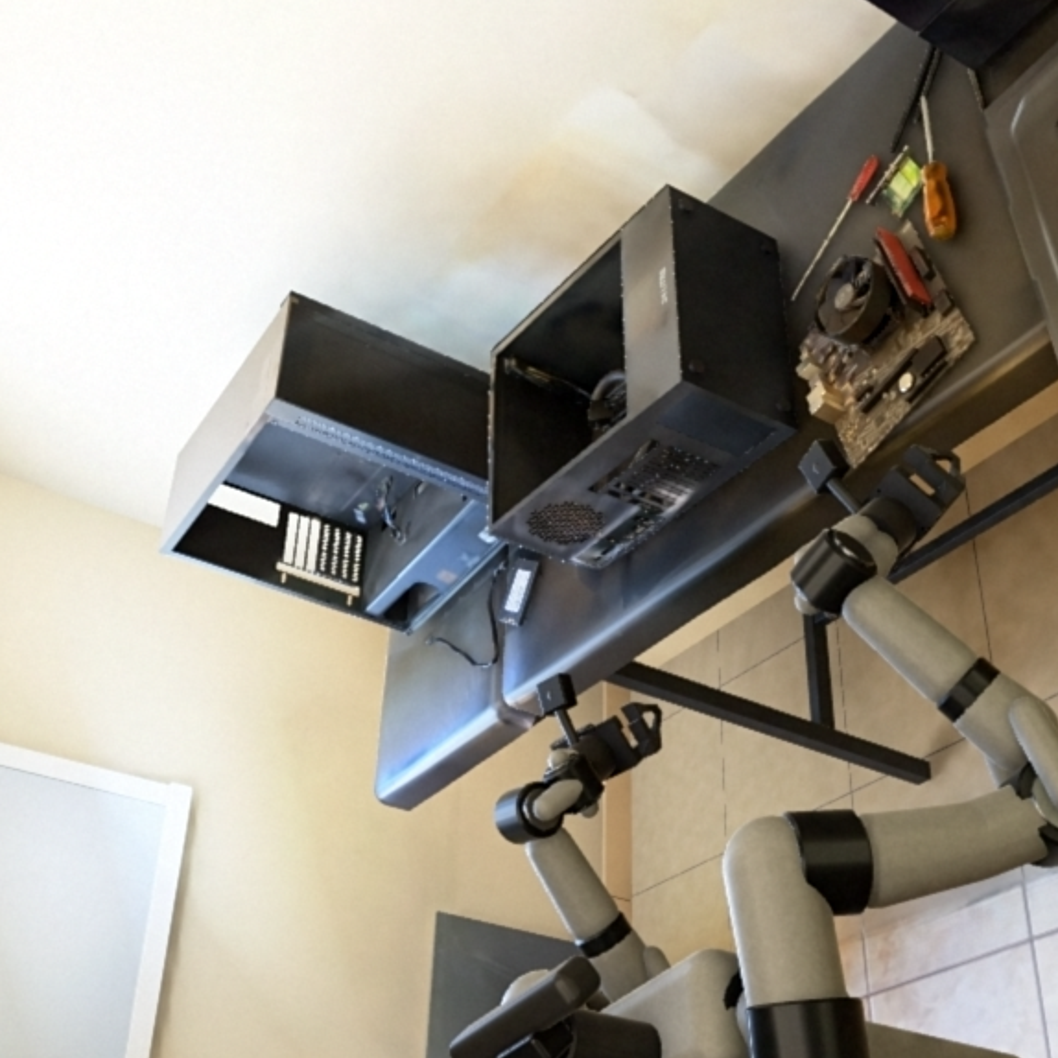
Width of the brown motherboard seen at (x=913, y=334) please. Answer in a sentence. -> The brown motherboard seen at (x=913, y=334) is roughly 21 cm across.
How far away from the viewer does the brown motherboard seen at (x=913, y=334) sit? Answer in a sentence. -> The z-distance from the camera to the brown motherboard seen at (x=913, y=334) is 180 cm.
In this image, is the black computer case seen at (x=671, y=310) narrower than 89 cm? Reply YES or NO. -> YES.
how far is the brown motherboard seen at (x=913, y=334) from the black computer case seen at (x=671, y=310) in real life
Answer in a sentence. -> The direct distance between the black computer case seen at (x=671, y=310) and the brown motherboard seen at (x=913, y=334) works out to 30 cm.
